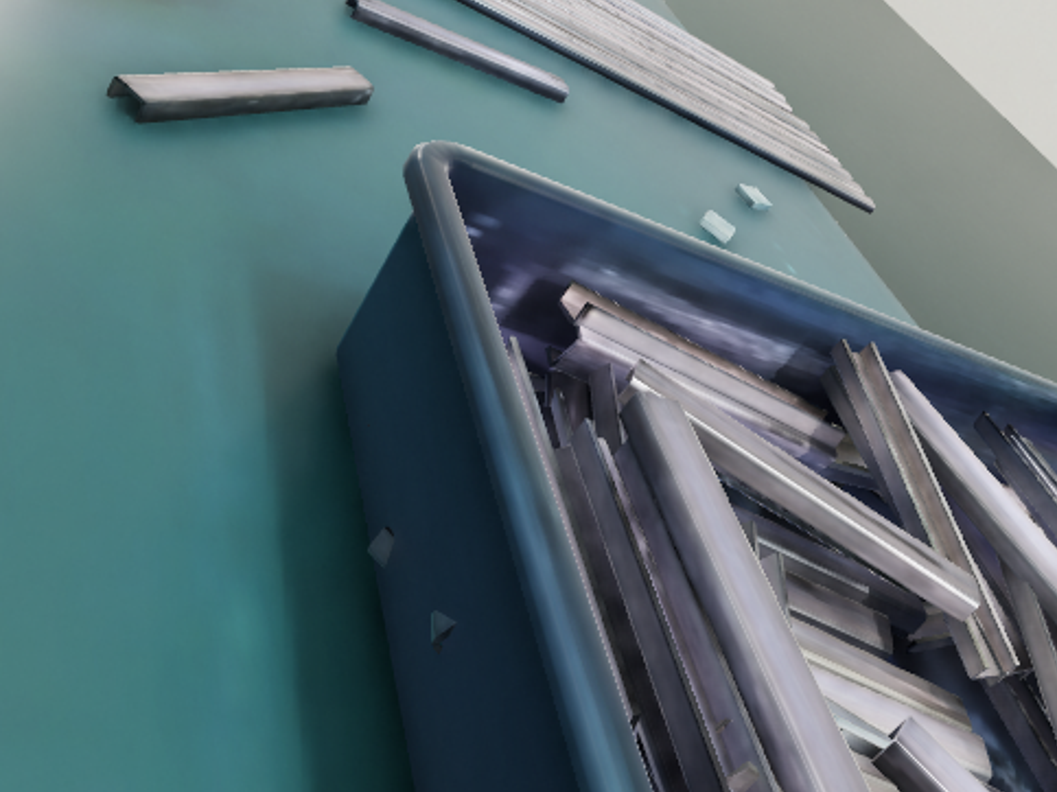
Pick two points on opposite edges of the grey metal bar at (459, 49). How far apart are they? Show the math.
True span ≈ 7.8 cm
Edges: (345, 1), (568, 95)
Span in the image = sqrt((568 - 345)^2 + (95 - 1)^2) = 242 px
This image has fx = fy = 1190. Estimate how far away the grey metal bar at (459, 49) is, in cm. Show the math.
Distance from the camera = focal length * true span / span in the image = 1190 * 7.8 / 242 = 38.4 cm
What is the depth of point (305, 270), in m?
0.242
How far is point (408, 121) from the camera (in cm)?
32.4
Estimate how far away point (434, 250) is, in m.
0.185
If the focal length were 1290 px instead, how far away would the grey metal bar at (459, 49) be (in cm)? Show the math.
Distance from the camera = focal length * true span / span in the image = 1290 * 7.8 / 242 = 41.6 cm
